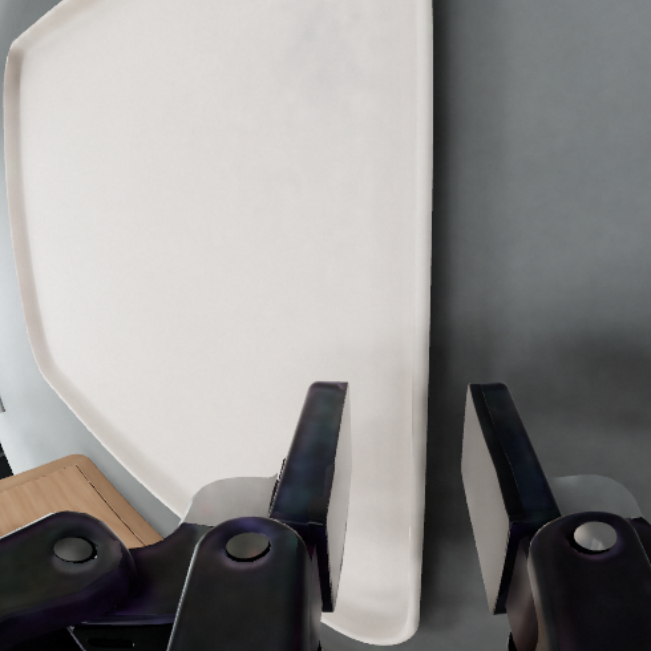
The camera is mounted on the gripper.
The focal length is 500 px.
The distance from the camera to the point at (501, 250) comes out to 4.1 inches.
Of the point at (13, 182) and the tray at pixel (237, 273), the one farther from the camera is the point at (13, 182).
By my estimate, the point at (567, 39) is 3.1 inches from the camera.
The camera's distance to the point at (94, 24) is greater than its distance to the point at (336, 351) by 2.2 inches.
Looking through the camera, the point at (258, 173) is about 5.7 inches away.
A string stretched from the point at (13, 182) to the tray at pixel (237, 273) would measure 11.5 inches.
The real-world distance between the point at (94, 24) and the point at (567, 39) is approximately 9.0 inches.
